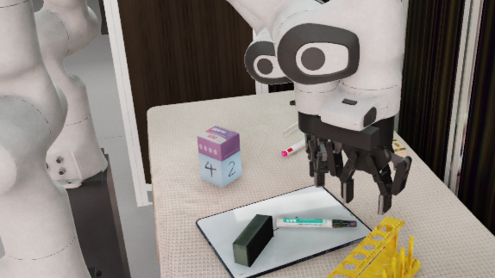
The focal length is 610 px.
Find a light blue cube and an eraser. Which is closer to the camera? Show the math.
Light blue cube: pixel (226, 174), depth: about 137.6 cm
Eraser: pixel (259, 229), depth: about 113.6 cm
Comparison: 113.6 < 137.6
Answer: eraser
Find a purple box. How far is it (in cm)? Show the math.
Pixel: (220, 139)
Edges: (196, 136), (239, 150)
Span in pixels = sqrt((239 - 196)^2 + (150 - 136)^2) = 45 px
Actual span: about 10.4 cm
Distance = focal length * actual span / span in pixels = 610 * 10.4 / 45 = 141.0 cm
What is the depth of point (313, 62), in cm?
80.1
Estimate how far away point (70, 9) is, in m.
1.252
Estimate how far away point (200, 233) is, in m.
1.221
